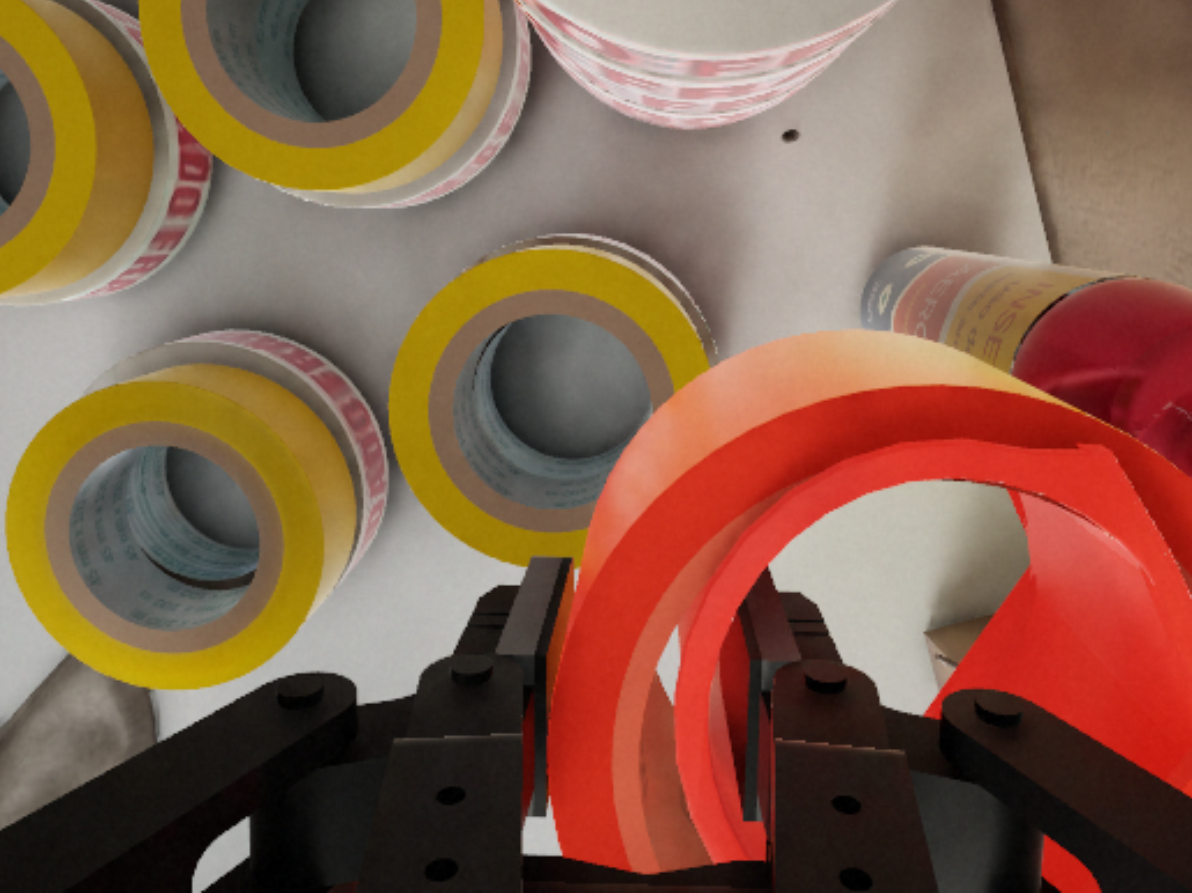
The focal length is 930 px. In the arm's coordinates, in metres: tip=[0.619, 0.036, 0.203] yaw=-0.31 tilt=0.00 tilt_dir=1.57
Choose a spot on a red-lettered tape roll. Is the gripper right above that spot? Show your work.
Red-lettered tape roll: pixel (281, 359)
Going straight down, the gripper lands at: (649, 384)
Error right in the image ≈ -0.163 m
Error up in the image ≈ -0.003 m
Image right, in the arm's axes = (cos(yaw), sin(yaw)) = (cos(-0.31), sin(-0.31)) = (0.952, -0.305)
Image up, in the arm's axes = (-sin(yaw), cos(yaw)) = (0.305, 0.952)
Move = error right × image right + error up × image up = -0.163 × (0.952, -0.305) + (-0.003) × (0.305, 0.952) = (-0.156, 0.047) m
Target = tip + move = (0.619, 0.036) + (-0.156, 0.047) = (0.463, 0.083) m
Length of the move = √((-0.156)² + 0.047²) = 0.163 m
Lined up (within 0.02 m)? 0.163 ≥ 0.02, so no
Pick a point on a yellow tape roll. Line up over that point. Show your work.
Yellow tape roll: pixel (258, 438)
Going straight down, the gripper lands at: (649, 384)
Error right in the image ≈ -0.154 m
Error up in the image ≈ -0.026 m
Image right, in the arm's axes = (cos(yaw), sin(yaw)) = (cos(-0.31), sin(-0.31)) = (0.952, -0.305)
Image up, in the arm's axes = (-sin(yaw), cos(yaw)) = (0.305, 0.952)
Move = error right × image right + error up × image up = -0.154 × (0.952, -0.305) + (-0.026) × (0.305, 0.952) = (-0.155, 0.022) m
Target = tip + move = (0.619, 0.036) + (-0.155, 0.022) = (0.464, 0.058) m
Length of the move = √((-0.155)² + 0.022²) = 0.157 m
Lined up before moving (within 0.02 m)? 0.157 ≥ 0.02, so no
